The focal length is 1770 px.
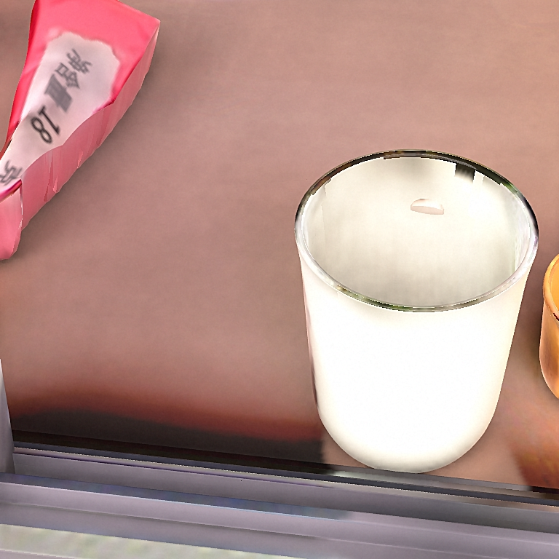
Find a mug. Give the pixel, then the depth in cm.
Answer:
[381,349], 62.3 cm

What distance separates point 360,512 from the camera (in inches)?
24.74

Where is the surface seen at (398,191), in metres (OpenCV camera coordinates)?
(0.045, -0.033, 0.673)

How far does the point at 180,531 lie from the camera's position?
636 millimetres

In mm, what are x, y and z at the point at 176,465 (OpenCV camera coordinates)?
(-38, 69, 660)

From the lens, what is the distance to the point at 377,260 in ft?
2.271

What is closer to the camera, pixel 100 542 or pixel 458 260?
pixel 100 542

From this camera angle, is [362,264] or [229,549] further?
[362,264]

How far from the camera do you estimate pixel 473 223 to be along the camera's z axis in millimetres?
671

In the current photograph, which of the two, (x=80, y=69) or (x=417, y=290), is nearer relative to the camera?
(x=417, y=290)

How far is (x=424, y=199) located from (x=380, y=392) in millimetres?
81

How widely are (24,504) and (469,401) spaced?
16.7 centimetres

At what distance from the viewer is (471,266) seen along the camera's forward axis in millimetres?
683

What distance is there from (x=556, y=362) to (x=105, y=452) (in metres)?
0.179

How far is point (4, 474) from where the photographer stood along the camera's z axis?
25.24 inches

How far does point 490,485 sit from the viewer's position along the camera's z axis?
67.3 cm

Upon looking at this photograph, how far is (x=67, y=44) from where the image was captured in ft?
2.663
